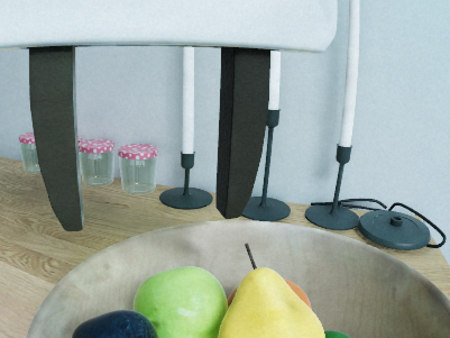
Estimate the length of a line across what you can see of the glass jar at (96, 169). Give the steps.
Real size ≈ 7.7 cm
Edges: (96, 152), (97, 186)
Size in the image = √((97 - 96)² + (186 - 152)²) = 34 px
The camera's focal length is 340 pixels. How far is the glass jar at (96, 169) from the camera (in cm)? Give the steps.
Depth = focal length × real size / size in the image = 340 × 7.7 / 34 = 77.0 cm
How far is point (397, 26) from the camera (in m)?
0.543
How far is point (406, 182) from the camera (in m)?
0.595
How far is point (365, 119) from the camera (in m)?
0.603
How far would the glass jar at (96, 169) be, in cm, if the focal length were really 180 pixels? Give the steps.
Depth = focal length × real size / size in the image = 180 × 7.7 / 34 = 40.8 cm
